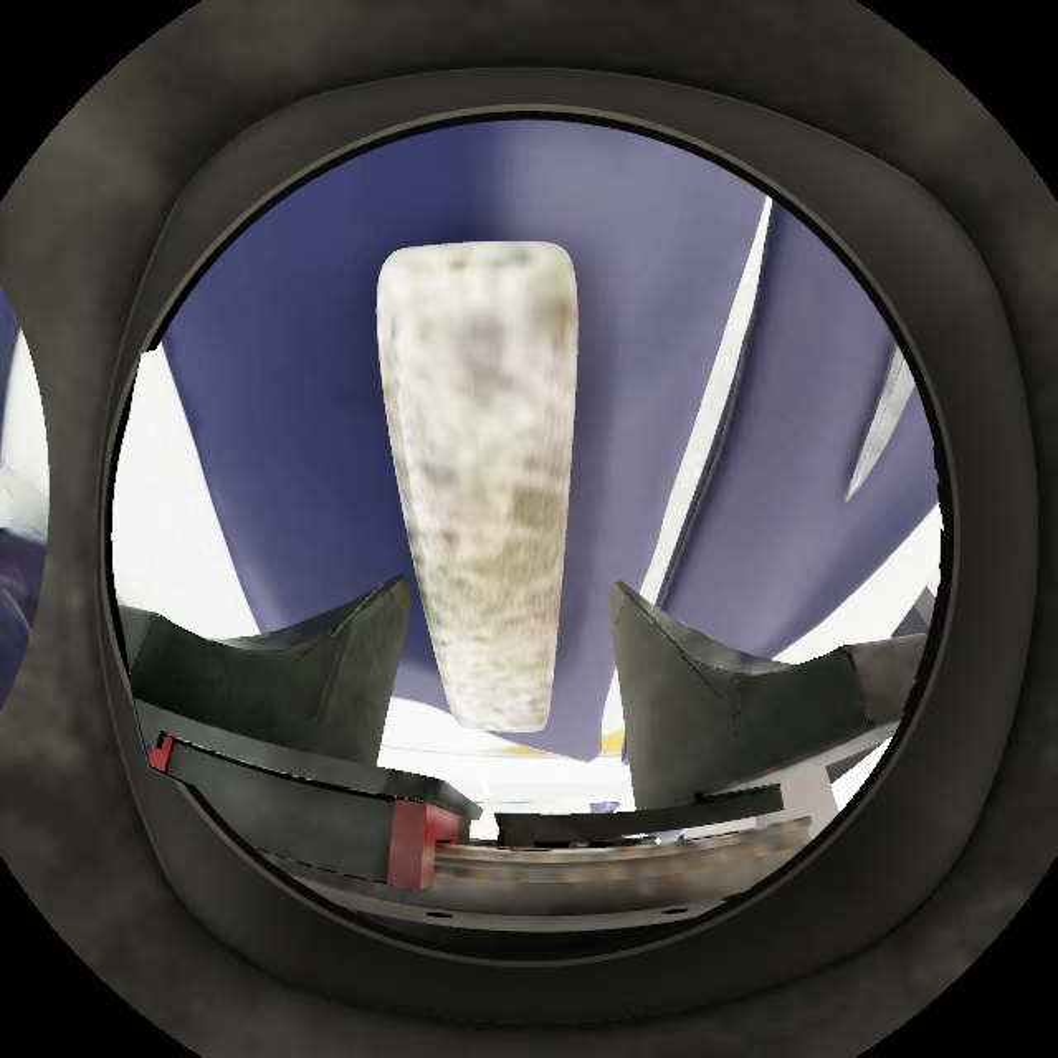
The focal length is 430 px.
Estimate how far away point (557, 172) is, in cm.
9.6
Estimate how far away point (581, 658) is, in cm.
23.3
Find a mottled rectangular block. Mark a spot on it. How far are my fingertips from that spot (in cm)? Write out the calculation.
Where the fingertips would meet: at (508, 575), depth ≈ 14.7 cm
Mottled rectangular block: at (473, 316), depth ≈ 9.0 cm
Forward = object depth − fingertip depth = 9.0 − 14.7 = -5.7 cm
Right of the fingertips ≈ -0.6 cm
Down from the fingertips ≈ -6.5 cm
Total distance = √(forward² + right² + down²) = √((-5.7)² + (-0.6)² + (-6.5)²) = 8.7 cm
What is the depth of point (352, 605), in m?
0.11
